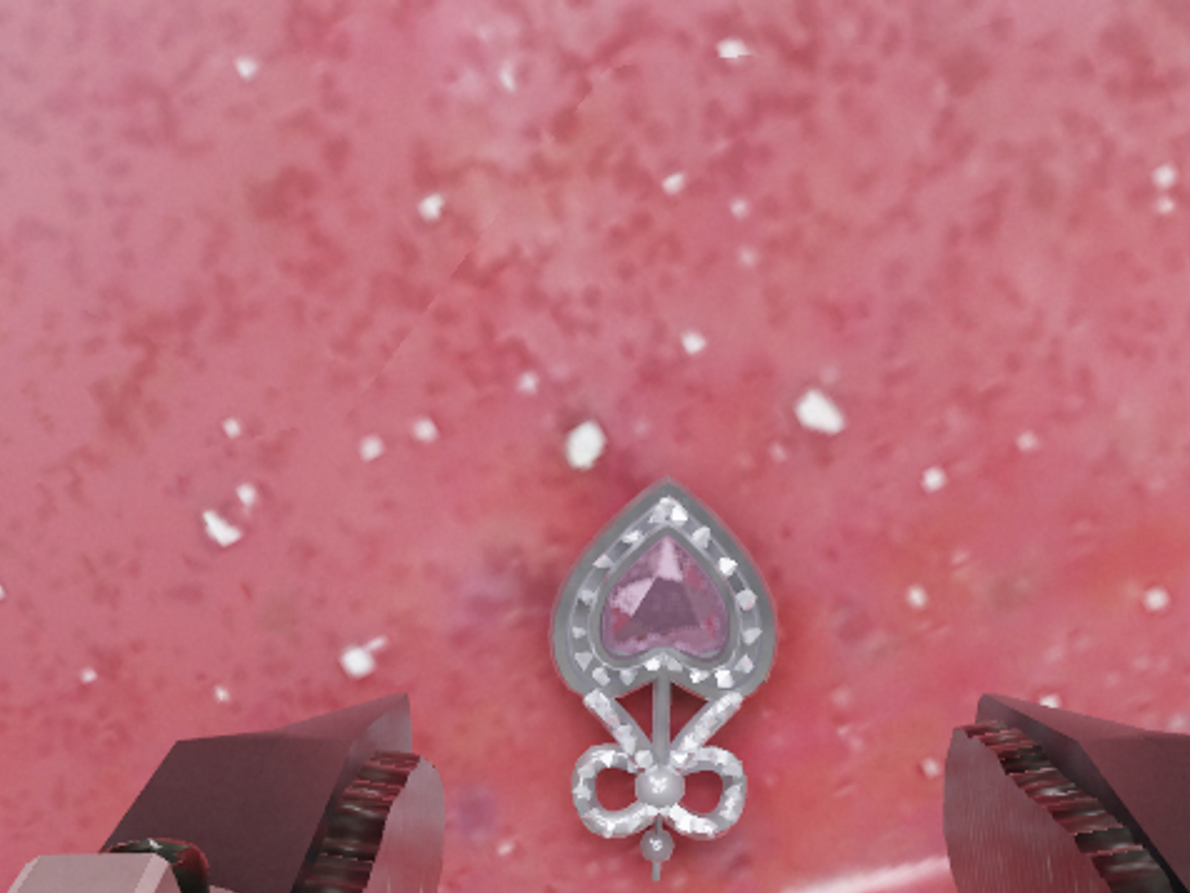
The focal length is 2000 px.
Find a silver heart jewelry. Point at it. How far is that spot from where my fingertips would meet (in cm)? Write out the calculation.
Where the fingertips would meet: pixel (692, 731), depth ≈ 16.0 cm
Silver heart jewelry: pixel (611, 601), depth ≈ 18.1 cm
Forward = object depth − fingertip depth = 18.1 − 16.0 = 2.1 cm
Right of the fingertips ≈ -0.7 cm
Down from the fingertips ≈ -1.0 cm
Distance = √(forward² + right² + down²) = √(2.1² + (-0.7)² + (-1.0)²) = 2.4 cm
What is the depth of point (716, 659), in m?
0.18
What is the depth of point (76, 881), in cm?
7.9
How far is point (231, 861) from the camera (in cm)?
10.4
